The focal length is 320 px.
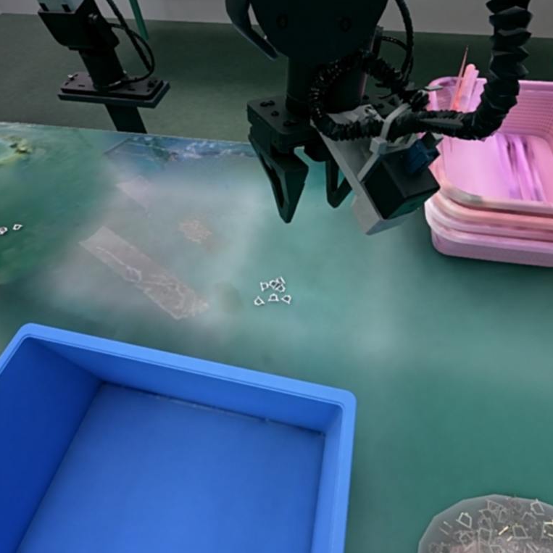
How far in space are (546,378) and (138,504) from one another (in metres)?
0.41

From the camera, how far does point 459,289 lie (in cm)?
39.4

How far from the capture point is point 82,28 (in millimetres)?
528

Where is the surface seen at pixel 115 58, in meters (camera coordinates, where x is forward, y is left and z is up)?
(0.613, 0.304, 0.412)

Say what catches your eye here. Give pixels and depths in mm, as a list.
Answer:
- nested basket [504,218]: 331 mm

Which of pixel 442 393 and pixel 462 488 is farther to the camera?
pixel 442 393

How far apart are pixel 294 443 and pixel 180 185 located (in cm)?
40.4

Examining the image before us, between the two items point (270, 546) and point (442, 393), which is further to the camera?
point (442, 393)

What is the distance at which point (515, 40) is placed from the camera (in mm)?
81

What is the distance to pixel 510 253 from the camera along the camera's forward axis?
384 mm

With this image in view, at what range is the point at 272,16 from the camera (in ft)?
0.45

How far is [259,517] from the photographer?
0.27 m

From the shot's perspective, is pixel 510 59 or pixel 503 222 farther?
pixel 503 222

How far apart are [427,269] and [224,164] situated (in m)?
0.35

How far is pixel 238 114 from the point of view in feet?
6.15

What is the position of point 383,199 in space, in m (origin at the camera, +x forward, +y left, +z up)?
(0.198, -0.065, 0.047)

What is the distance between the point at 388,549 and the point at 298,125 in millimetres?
337

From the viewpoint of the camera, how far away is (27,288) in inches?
16.44
